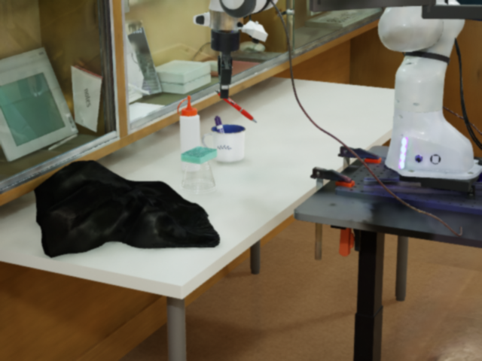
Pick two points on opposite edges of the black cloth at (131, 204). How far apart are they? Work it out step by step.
Actual size ~ 36.4 cm
Edge pixels: (36, 211), (188, 201)
Size in the image = sqrt((188 - 36)**2 + (211 - 201)**2) = 152 px
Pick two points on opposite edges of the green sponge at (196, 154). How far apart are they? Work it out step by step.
Actual size ~ 8.2 cm
Edge pixels: (183, 152), (214, 157)
Size in the image = sqrt((214 - 183)**2 + (157 - 152)**2) = 31 px
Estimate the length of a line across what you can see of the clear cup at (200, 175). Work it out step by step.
Actual size ~ 7.7 cm
Edge pixels: (183, 177), (212, 175)
Size in the image = sqrt((212 - 183)**2 + (177 - 175)**2) = 29 px
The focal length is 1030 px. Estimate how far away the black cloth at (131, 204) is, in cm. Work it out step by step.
Depth = focal length * actual size / size in the image = 1030 * 36.4 / 152 = 246.7 cm
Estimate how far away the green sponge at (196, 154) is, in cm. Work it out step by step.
Depth = focal length * actual size / size in the image = 1030 * 8.2 / 31 = 272.5 cm
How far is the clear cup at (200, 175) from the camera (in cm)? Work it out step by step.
Depth = focal length * actual size / size in the image = 1030 * 7.7 / 29 = 273.5 cm
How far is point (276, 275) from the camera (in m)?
4.065
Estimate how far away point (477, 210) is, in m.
2.246
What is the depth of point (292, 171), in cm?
280.4
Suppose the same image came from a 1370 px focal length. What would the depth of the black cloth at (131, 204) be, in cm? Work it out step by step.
Depth = focal length * actual size / size in the image = 1370 * 36.4 / 152 = 328.1 cm
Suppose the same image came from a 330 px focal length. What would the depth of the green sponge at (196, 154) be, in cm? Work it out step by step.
Depth = focal length * actual size / size in the image = 330 * 8.2 / 31 = 87.3 cm
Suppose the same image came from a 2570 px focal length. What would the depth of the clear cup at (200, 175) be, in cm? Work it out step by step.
Depth = focal length * actual size / size in the image = 2570 * 7.7 / 29 = 682.4 cm
